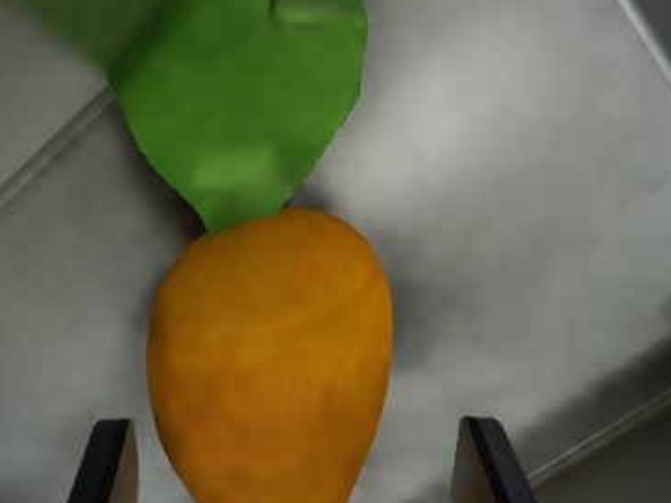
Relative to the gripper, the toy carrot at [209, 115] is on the left.
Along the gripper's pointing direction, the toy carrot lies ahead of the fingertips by 1.8 cm.
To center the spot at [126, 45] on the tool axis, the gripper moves 2.9 cm to the left and 7.2 cm up.
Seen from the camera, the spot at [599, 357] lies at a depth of 13.7 cm.
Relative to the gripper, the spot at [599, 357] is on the right.
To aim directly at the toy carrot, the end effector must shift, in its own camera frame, up.
